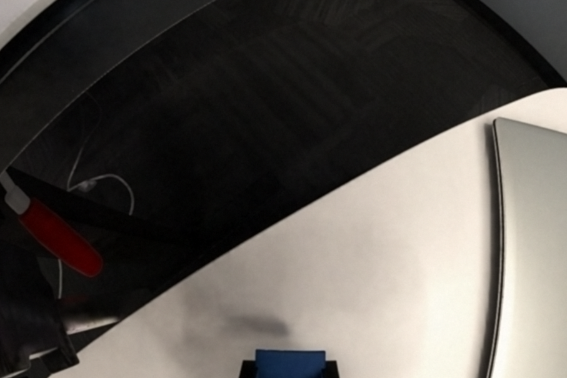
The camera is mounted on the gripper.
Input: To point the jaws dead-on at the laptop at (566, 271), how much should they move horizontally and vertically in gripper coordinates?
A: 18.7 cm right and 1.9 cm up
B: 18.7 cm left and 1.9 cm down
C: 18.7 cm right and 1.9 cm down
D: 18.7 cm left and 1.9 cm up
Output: A
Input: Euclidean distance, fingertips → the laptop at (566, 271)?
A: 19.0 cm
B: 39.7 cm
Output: A
